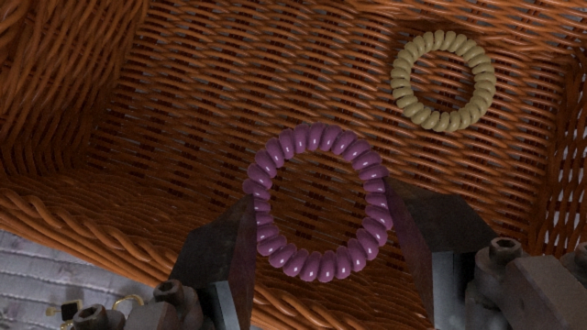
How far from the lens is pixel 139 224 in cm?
17.9

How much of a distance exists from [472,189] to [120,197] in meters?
0.176

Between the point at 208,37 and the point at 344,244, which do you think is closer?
the point at 344,244

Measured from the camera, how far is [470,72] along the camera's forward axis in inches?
8.45

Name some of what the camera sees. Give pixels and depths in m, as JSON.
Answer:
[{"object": "purple coil hair tie", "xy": [275, 149], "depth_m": 0.137}, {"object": "cream coil hair tie", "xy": [411, 49], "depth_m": 0.207}]

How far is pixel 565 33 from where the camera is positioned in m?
0.202

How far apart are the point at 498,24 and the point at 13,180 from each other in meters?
0.252

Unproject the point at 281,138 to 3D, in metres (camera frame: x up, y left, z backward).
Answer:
(0.009, 0.004, -0.138)

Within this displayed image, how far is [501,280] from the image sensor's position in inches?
2.62

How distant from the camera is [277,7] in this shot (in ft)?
0.748

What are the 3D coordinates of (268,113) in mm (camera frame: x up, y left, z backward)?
(28, 14, -214)

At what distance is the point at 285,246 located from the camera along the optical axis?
134 millimetres

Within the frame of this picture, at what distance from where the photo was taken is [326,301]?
0.162m

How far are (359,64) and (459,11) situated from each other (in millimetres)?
59

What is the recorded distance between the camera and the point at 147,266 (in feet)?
0.506

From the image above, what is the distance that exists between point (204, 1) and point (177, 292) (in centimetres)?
20.4

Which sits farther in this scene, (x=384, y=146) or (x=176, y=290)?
(x=384, y=146)

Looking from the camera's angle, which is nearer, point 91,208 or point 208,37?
point 91,208
